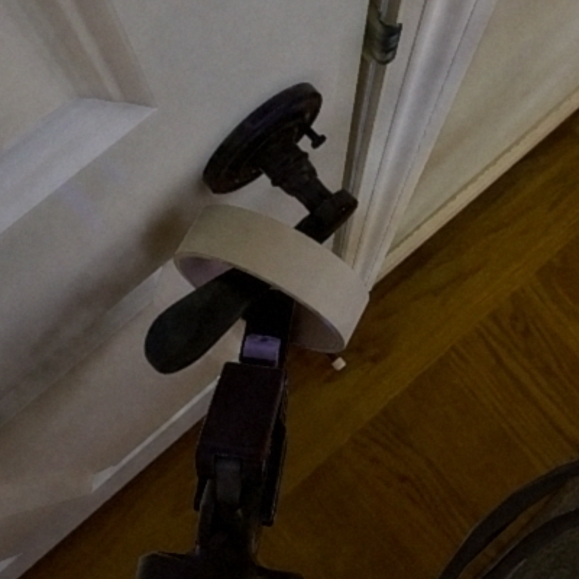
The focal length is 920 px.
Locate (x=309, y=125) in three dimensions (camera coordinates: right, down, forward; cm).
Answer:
(0.9, -7.4, 41.1)

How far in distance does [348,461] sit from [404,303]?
237 mm

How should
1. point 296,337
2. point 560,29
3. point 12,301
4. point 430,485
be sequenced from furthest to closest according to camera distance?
point 430,485 > point 560,29 > point 296,337 > point 12,301

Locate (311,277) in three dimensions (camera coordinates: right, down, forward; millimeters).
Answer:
(9, -5, 374)

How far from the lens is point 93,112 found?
296 millimetres

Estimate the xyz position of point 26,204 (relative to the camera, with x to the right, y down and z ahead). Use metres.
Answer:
(-0.084, -0.027, 0.301)

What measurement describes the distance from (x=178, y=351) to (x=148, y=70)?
136 millimetres

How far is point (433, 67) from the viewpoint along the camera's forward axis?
0.48 m

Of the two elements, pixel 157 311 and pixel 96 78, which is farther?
pixel 157 311

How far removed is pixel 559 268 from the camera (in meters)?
1.32

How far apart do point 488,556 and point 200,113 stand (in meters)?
1.06

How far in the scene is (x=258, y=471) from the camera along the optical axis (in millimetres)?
366

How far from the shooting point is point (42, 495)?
858mm

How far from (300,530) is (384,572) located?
5.04 inches

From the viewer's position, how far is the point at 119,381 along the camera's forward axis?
25.35 inches

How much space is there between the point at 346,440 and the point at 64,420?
716 mm

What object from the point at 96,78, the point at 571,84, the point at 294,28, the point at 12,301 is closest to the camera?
the point at 96,78

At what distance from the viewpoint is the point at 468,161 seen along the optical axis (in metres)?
1.02

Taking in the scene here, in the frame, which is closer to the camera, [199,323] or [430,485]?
[199,323]

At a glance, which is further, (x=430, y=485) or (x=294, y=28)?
(x=430, y=485)

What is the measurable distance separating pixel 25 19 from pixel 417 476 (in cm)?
111.9

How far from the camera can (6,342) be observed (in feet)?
1.30

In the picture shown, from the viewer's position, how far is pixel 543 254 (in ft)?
4.34
